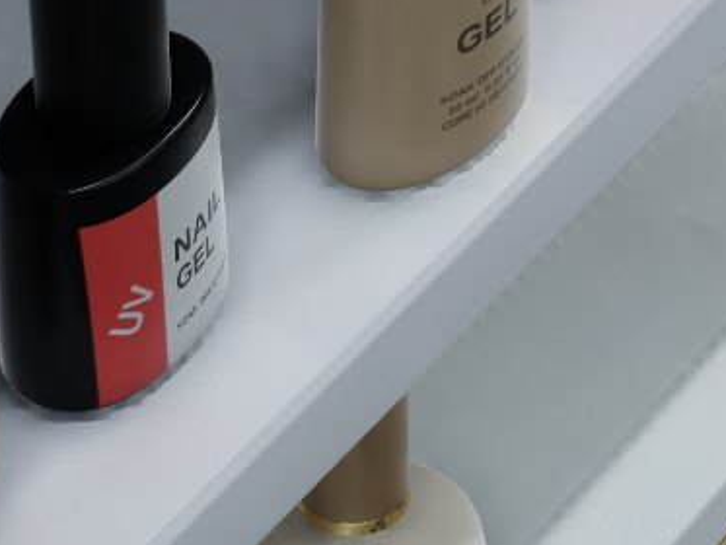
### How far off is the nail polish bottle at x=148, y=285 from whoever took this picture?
430 mm

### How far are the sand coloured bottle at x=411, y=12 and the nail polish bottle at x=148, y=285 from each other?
49 mm

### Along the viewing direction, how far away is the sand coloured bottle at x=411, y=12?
448 mm

